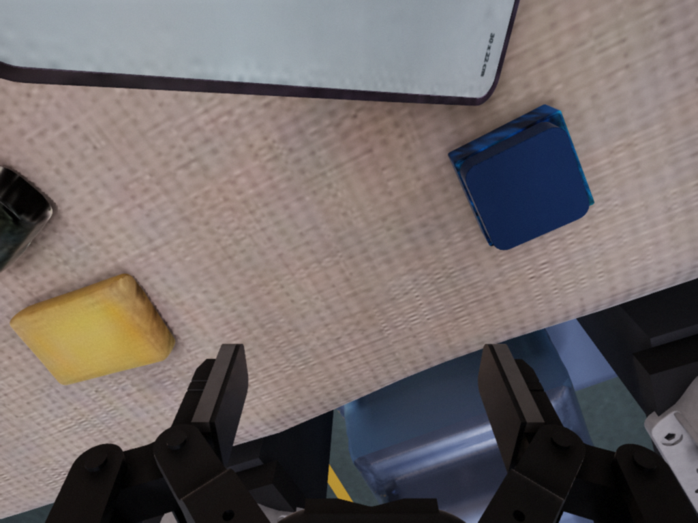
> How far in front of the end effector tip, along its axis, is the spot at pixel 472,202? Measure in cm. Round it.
Along where the gripper points, the separation between its tips and the spot at pixel 472,202 is 13 centimeters.
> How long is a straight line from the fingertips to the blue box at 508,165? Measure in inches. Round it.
From the end effector fingertips to the blue box at 508,165 it is 6 inches.
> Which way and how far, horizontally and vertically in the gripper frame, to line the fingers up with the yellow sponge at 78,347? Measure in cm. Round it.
The in-plane displacement from the gripper axis to the yellow sponge at 78,347 amounts to 21 centimeters to the left and 11 centimeters down.
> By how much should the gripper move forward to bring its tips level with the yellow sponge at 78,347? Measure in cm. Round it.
The approach depth from the fingertips to the yellow sponge at 78,347 is about 14 centimeters.
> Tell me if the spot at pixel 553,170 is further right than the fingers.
yes
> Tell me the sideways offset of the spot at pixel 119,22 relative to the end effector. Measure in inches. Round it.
Compared with the fingertips, the spot at pixel 119,22 sits off to the side by 3 inches to the left.
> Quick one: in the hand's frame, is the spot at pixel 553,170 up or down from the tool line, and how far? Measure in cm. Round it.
For the arm to point straight at the spot at pixel 553,170, its up/down shift in the gripper frame is 4 centimeters up.
